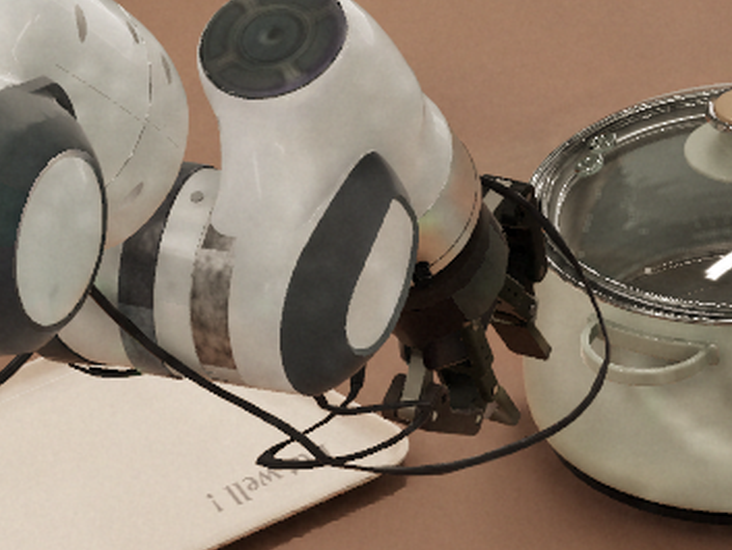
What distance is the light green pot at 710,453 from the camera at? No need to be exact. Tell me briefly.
Depth: 3.6 meters.
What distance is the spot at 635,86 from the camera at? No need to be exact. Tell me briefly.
Depth: 4.1 meters.
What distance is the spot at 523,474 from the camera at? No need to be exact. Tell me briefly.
Depth: 3.7 meters.
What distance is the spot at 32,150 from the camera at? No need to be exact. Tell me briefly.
Depth: 2.8 meters.
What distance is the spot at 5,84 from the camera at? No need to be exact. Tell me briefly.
Depth: 2.8 meters.
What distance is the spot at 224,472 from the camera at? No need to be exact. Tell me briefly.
Depth: 3.7 meters.
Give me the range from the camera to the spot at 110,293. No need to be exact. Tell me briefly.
The camera is 3.2 meters from the spot at 110,293.
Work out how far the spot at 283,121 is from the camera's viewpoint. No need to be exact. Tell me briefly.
The camera is 3.1 meters from the spot at 283,121.
